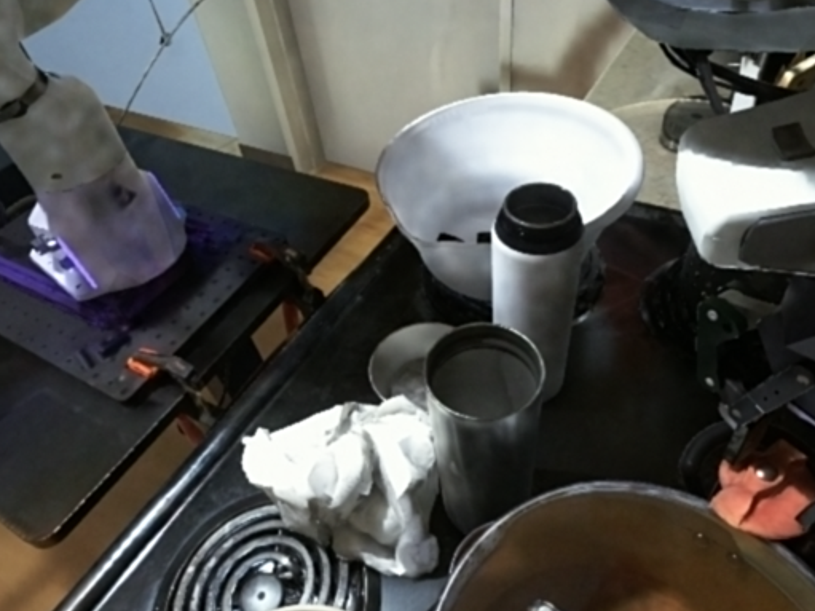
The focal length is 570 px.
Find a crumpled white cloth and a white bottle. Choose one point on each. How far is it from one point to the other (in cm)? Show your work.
Crumpled white cloth: pixel (324, 495), depth ≈ 41.9 cm
White bottle: pixel (549, 243), depth ≈ 41.7 cm
Gap in the image plane ≈ 24.7 cm
Depth gap = 41.9 - 41.7 = 0.2 cm
Straight-line distance = √(gap in the image plane² + depth gap²) = √(24.7² + 0.2²) = 24.7 cm
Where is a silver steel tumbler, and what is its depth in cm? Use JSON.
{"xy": [484, 370], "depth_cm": 42.6}
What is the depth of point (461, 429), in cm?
35.4
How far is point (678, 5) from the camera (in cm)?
16.2
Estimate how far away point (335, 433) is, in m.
0.504
